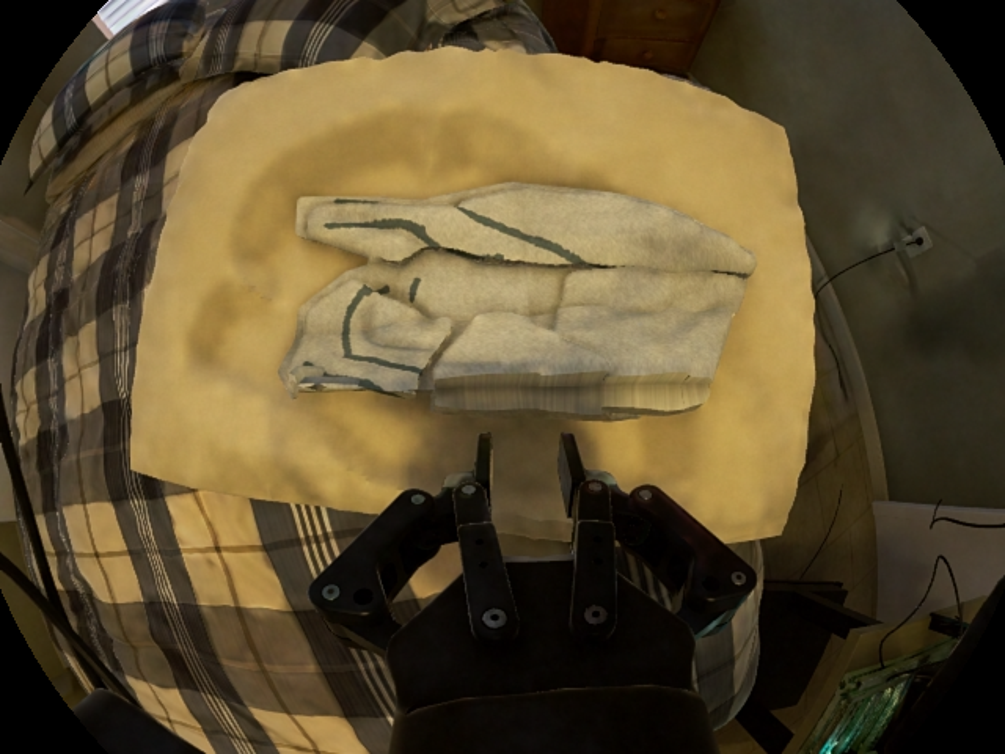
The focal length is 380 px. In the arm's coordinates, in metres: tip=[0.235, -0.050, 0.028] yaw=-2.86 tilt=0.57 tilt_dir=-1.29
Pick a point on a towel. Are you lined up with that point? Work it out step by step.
Towel: at (581, 310)
Going straight down, the gripper lands at: (517, 444)
Offset right in the picture ≈ 0.042 m
Offset up in the picture ≈ 0.088 m
Picture right, in the arm's axes = (cos(yaw), sin(yaw)) = (cos(-2.86), sin(-2.86)) = (-0.961, -0.278)
Picture up, in the arm's axes = (-sin(yaw), cos(yaw)) = (0.278, -0.961)
Move = offset right × picture right + offset up × picture up = 0.042 × (-0.961, -0.278) + 0.088 × (0.278, -0.961) = (-0.016, -0.096) m
Target = tip + move = (0.235, -0.050) + (-0.016, -0.096) = (0.219, -0.146) m
Length of the move = √((-0.016)² + (-0.096)²) = 0.097 m
Lined up (within 0.02 m)? 0.097 ≥ 0.02, so no
